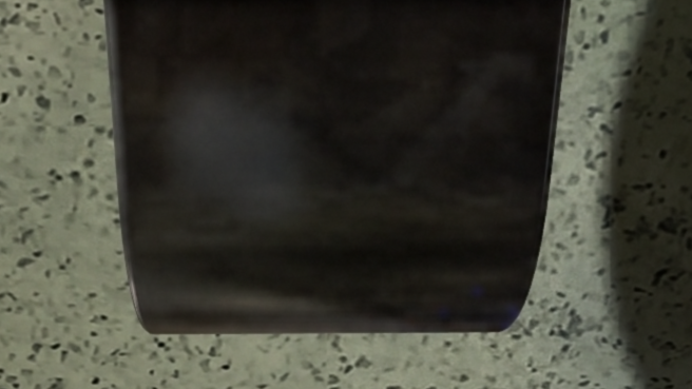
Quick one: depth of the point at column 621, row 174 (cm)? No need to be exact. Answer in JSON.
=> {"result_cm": 36}
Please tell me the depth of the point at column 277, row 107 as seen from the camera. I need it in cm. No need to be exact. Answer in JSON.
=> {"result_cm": 7}
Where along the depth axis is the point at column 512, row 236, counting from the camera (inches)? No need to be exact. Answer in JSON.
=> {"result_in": 3}
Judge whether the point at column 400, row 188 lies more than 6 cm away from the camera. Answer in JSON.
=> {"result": true}
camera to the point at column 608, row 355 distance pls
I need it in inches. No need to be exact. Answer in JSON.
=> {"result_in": 15}
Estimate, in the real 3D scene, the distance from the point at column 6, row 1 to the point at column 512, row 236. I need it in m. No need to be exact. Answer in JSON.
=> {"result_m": 0.28}
